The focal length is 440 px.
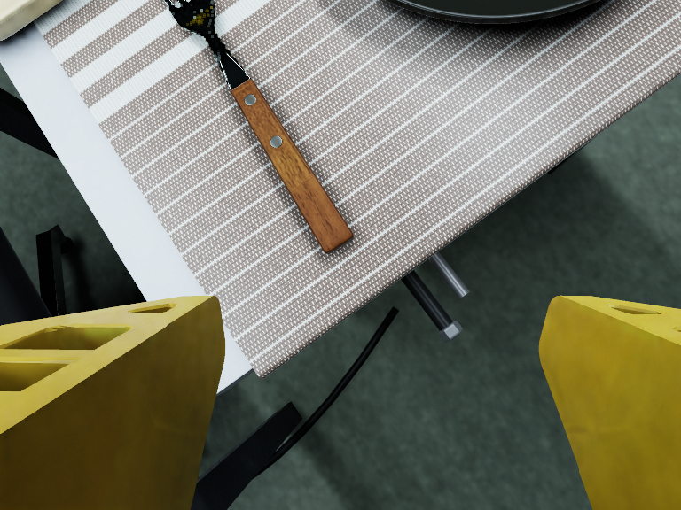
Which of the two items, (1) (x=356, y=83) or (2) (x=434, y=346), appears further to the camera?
(2) (x=434, y=346)

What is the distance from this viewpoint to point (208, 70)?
0.783 ft

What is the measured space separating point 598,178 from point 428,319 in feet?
1.482

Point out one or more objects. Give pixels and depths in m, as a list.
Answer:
- fork [310,204]: 0.211 m

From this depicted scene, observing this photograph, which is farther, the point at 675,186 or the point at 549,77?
the point at 675,186

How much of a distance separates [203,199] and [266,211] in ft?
0.112

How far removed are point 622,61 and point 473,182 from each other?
0.094 meters

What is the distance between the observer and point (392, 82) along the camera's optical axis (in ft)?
0.745

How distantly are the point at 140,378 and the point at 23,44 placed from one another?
11.50 inches

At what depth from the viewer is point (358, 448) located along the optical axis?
0.880 metres

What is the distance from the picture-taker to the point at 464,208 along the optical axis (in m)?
0.214

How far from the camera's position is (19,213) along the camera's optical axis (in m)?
1.028

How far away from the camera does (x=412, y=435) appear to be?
34.38 inches

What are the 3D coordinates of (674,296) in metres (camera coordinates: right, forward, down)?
(0.649, 0.861, 0.080)

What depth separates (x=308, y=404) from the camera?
2.958 feet

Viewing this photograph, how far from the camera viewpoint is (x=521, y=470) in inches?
33.25

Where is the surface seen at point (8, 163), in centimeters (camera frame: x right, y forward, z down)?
(-78.7, 105.0, -21.7)

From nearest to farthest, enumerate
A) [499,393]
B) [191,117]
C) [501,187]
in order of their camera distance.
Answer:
[501,187], [191,117], [499,393]
